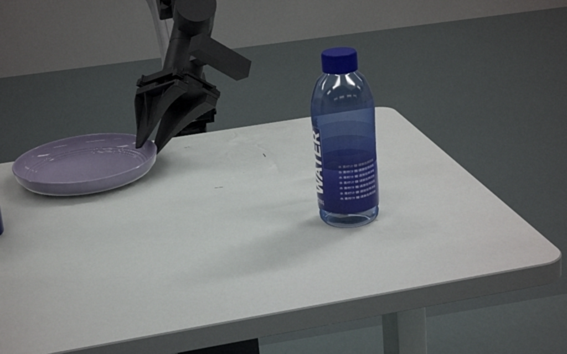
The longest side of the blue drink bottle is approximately 0.21 m.
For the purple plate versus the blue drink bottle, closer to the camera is the blue drink bottle.
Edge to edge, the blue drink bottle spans 0.07 m.
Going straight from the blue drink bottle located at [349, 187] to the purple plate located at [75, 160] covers 0.49 m.
